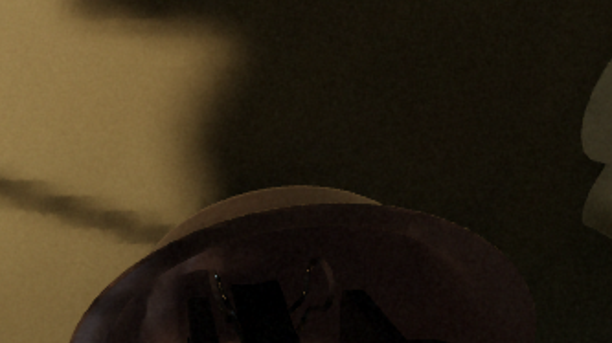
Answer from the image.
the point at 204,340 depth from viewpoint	13.1 centimetres.
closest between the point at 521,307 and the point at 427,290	The point at 521,307.
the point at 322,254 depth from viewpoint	17.8 centimetres.
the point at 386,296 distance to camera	18.5 centimetres.
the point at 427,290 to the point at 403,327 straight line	1.8 centimetres.
